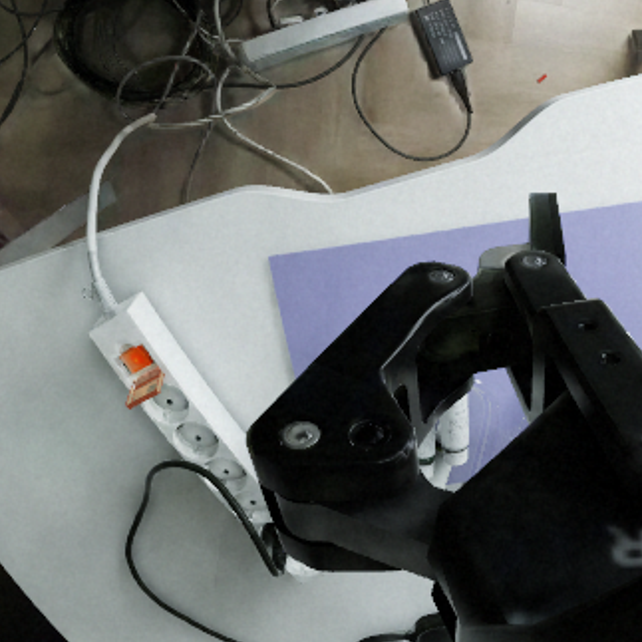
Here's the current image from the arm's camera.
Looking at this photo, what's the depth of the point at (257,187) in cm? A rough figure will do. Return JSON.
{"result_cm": 49}

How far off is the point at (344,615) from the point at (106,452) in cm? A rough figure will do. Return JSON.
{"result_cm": 32}

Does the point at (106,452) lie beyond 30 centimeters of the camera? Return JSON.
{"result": true}

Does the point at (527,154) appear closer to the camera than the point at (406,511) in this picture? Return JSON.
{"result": false}

